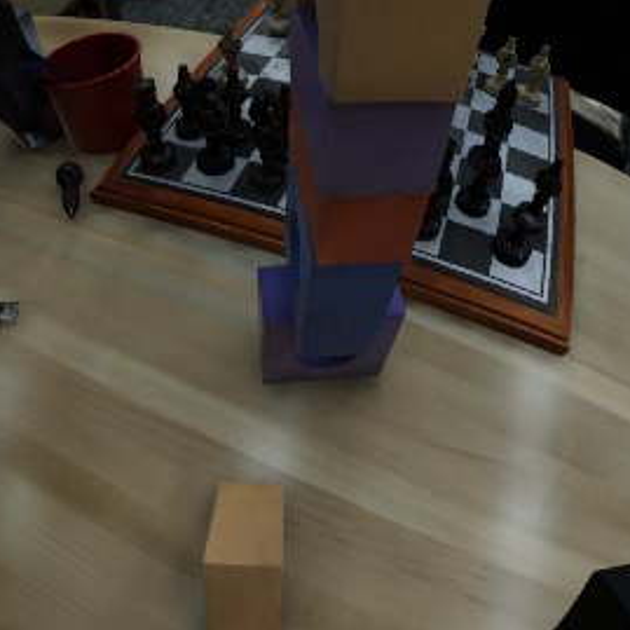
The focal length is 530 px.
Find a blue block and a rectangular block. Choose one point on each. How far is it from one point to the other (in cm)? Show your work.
Blue block: pixel (361, 298), depth ≈ 21.2 cm
Rectangular block: pixel (254, 614), depth ≈ 24.6 cm
Difference in the image plane ≈ 15.7 cm
Depth difference = 24.6 − 21.2 = 3.4 cm
Straight-line distance = √(difference in the image plane² + depth difference²) = √(15.7² + 3.4²) = 16.1 cm
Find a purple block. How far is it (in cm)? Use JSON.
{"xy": [375, 162], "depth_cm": 14.3}
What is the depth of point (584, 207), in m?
0.395
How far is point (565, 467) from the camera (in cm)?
29.7
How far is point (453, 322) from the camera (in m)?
0.347
